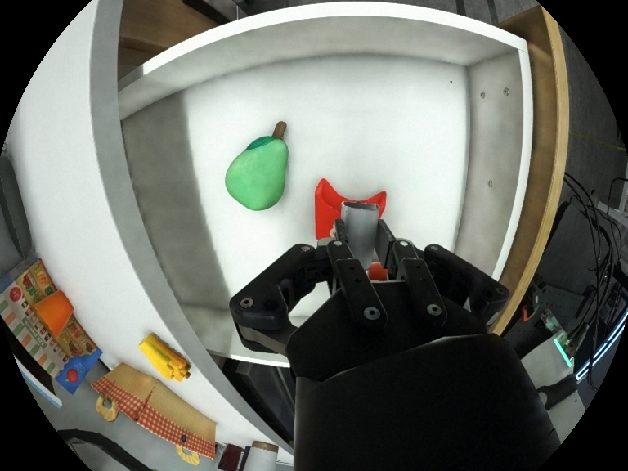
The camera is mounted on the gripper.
- lateral gap from the jaws to the green pear (mm; count right as positive): -92
- tool-frame up/down offset to the green pear (mm; use signs: + is down): -34
- the green pear approach depth from the gripper tips (mm): 49
